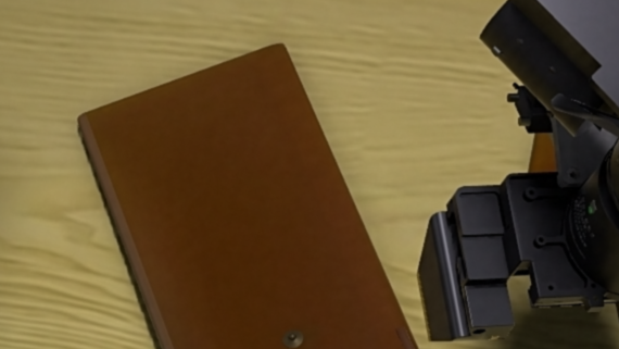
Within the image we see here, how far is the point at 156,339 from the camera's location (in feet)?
5.11

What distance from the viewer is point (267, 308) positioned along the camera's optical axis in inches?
60.33

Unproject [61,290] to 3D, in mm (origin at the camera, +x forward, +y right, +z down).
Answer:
(1583, -128, 60)

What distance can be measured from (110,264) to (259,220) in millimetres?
83

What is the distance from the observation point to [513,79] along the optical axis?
5.307 feet

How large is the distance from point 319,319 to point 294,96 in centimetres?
14.8

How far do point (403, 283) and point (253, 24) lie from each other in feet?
0.63

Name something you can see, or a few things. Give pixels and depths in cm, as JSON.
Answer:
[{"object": "brown leather blade guard", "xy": [256, 274], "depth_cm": 154.7}]

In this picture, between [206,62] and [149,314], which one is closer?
[149,314]

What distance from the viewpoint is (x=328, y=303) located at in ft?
5.01

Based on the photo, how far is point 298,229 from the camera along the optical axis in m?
1.56

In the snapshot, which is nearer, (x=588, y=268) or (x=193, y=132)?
(x=588, y=268)

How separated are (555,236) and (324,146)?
275 millimetres

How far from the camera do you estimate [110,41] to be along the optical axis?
1.67 m

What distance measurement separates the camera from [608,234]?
130.1 cm

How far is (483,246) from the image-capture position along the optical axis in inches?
53.05

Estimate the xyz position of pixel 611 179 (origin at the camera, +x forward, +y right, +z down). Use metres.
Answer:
(1.286, 0.127, 0.002)

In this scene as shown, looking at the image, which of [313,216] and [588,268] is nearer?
[588,268]
